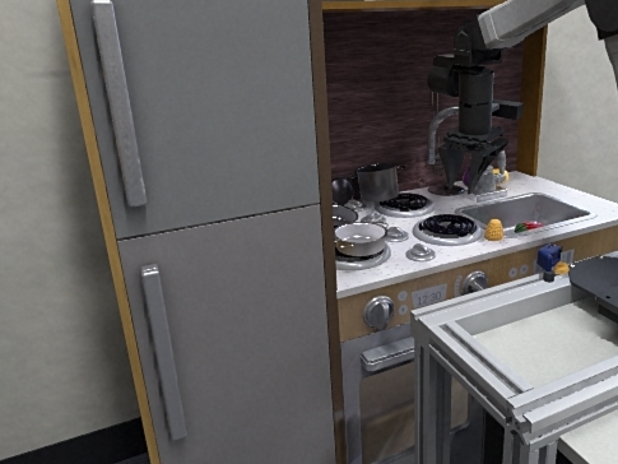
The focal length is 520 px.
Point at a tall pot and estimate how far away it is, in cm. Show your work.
Location: (372, 179)
Edges: (359, 184), (397, 180)
Apparent size = √((397 - 359)² + (184 - 180)²) = 38 px
Real size ≈ 8.3 cm
Depth = focal length · real size / apparent size = 520 · 8.3 / 38 = 113.6 cm
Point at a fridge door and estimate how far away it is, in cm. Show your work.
Location: (263, 284)
Edges: (141, 362), (328, 350)
Apparent size = √((328 - 141)² + (362 - 350)²) = 187 px
Real size ≈ 27.1 cm
Depth = focal length · real size / apparent size = 520 · 27.1 / 187 = 75.4 cm
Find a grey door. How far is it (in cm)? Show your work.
Location: (152, 41)
Edges: (81, 63), (308, 22)
Apparent size = √((308 - 81)² + (63 - 22)²) = 231 px
Real size ≈ 26.7 cm
Depth = focal length · real size / apparent size = 520 · 26.7 / 231 = 60.1 cm
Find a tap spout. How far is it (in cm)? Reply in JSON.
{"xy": [438, 117], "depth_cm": 113.5}
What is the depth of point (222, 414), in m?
0.762
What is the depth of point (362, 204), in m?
1.140
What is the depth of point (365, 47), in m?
1.097
